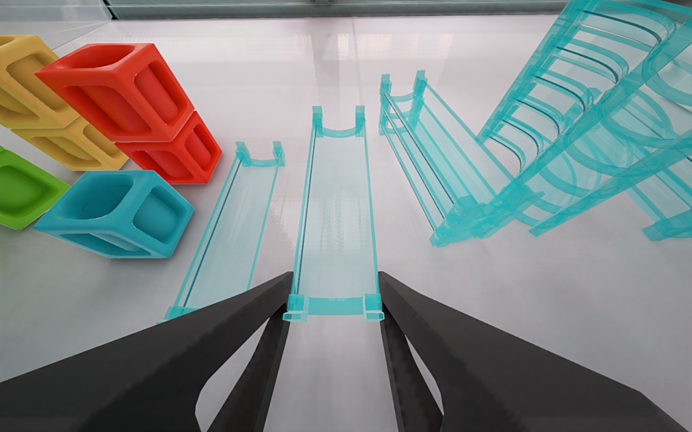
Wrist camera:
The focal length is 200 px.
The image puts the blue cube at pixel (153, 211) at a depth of 13.4 centimetres.
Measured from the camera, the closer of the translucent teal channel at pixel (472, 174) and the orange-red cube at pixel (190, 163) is the translucent teal channel.
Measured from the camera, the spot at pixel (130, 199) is 11.8 centimetres away.
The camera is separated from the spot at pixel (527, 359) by 3.1 centimetres.
